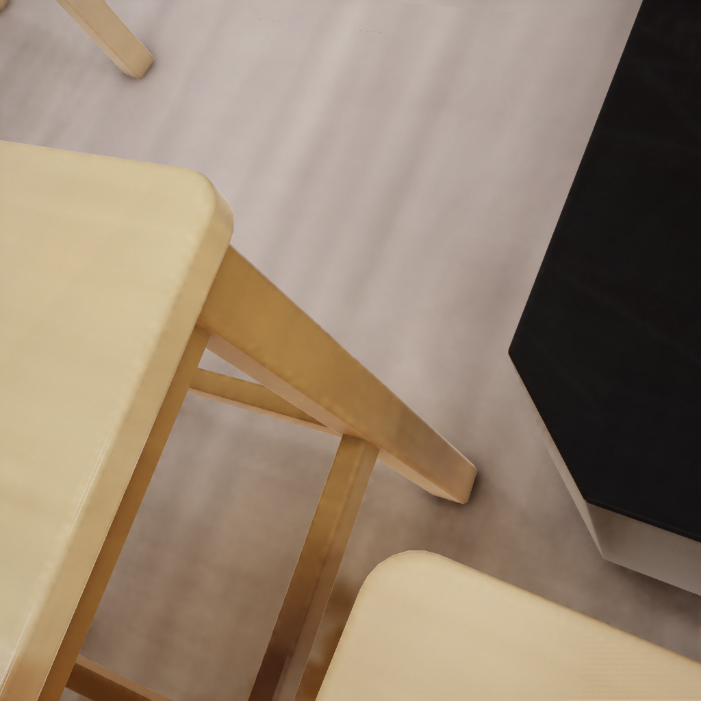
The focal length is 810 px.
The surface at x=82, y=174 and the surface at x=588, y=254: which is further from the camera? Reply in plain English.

The more distant is the surface at x=588, y=254.

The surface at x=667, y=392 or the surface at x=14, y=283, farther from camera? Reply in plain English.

Farther: the surface at x=667, y=392

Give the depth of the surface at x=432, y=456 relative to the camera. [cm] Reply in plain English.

About 54.7 cm.

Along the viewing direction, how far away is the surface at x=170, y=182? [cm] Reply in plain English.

I'd say 27.5 cm.

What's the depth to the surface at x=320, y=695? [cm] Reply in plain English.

Looks like 19.9 cm.

